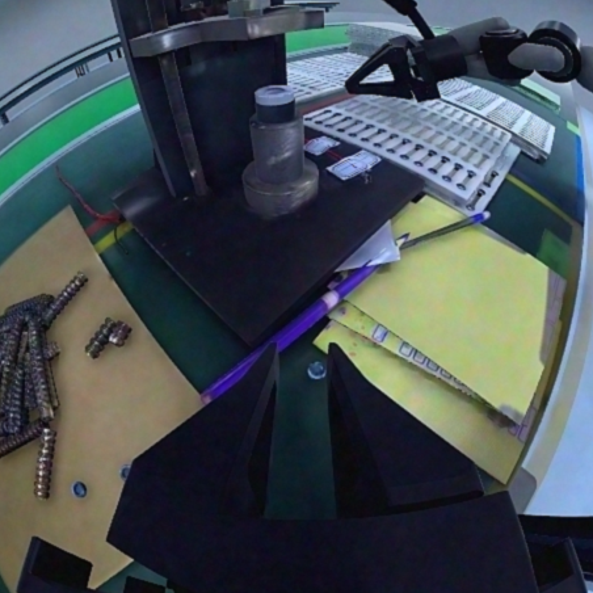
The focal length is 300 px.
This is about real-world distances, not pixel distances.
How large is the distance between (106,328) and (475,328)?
24.0 cm

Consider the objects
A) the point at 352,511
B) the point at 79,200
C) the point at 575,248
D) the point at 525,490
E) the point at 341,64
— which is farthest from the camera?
the point at 525,490

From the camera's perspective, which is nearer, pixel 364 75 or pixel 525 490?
pixel 364 75

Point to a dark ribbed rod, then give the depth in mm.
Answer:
(5, 391), 137 mm

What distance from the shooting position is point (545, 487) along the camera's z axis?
66.1 cm

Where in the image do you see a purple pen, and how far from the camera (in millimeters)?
(298,328), 170 millimeters

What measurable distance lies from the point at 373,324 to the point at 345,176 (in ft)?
0.425

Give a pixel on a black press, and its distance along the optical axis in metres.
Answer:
(235,198), 0.228 metres

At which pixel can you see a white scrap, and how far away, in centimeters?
(365,252), 19.9 centimeters

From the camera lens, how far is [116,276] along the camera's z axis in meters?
0.212

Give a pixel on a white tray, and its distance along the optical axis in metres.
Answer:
(453, 134), 0.297 metres

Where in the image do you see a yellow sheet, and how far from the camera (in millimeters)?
(454, 318), 171 millimeters

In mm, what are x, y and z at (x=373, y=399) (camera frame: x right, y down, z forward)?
(19, 25, 69)

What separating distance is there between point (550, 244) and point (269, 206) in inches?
10.78

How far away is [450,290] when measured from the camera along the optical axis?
18.3 cm

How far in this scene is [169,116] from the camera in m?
0.178

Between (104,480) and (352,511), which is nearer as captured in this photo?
(352,511)

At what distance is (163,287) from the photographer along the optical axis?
0.204 meters

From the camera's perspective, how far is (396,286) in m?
0.189

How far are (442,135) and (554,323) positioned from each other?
0.817 ft

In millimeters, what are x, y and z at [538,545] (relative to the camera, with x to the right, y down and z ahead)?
(396, 407, 252)

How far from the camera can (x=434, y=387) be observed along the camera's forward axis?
15.8 cm

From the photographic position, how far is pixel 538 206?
254mm
